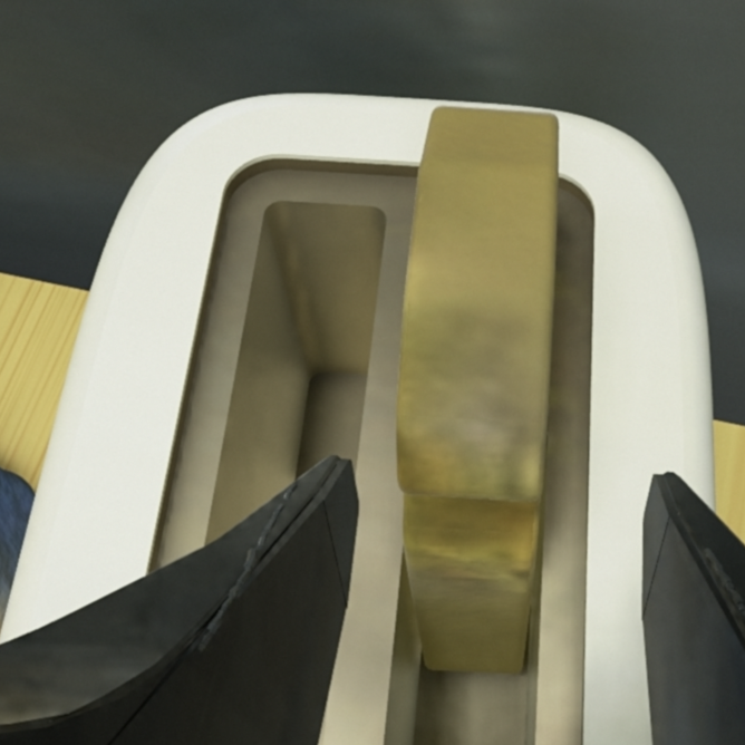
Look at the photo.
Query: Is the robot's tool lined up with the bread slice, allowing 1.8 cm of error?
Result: no
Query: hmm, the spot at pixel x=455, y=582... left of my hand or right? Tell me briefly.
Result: From what I can see, left.
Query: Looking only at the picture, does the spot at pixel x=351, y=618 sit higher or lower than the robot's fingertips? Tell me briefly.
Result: In the picture, the spot at pixel x=351, y=618 appears lower than the robot's fingertips.
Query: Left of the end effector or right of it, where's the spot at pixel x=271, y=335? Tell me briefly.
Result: Should be left.
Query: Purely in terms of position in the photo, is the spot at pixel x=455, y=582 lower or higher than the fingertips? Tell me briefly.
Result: In the photo, the spot at pixel x=455, y=582 appears lower than the fingertips.
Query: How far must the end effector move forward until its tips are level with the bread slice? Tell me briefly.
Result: Approximately 3.3 cm.
